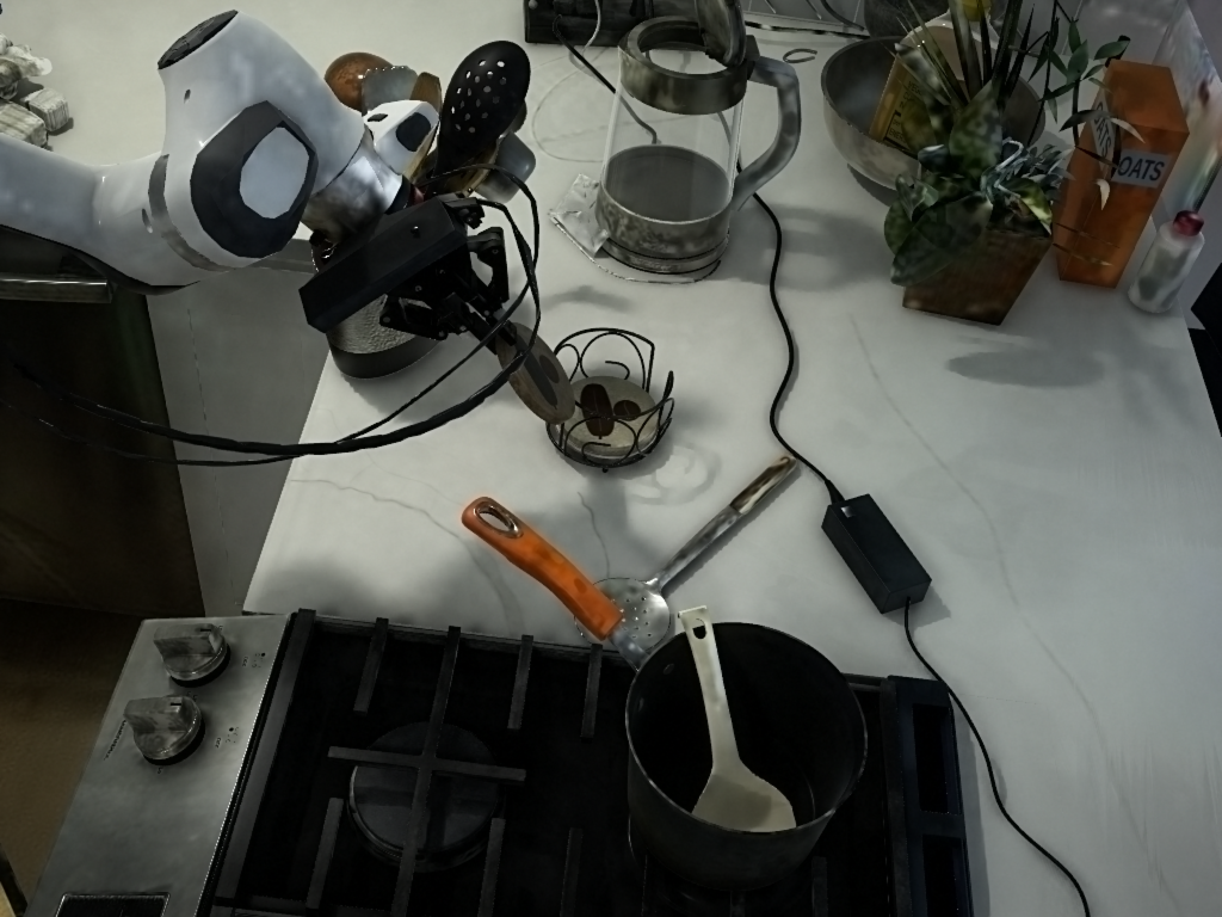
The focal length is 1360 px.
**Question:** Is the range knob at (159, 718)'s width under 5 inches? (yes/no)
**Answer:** Yes

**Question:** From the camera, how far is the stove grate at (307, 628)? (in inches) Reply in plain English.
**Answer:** From where the picture was taken, the stove grate at (307, 628) is about 43.7 inches away.

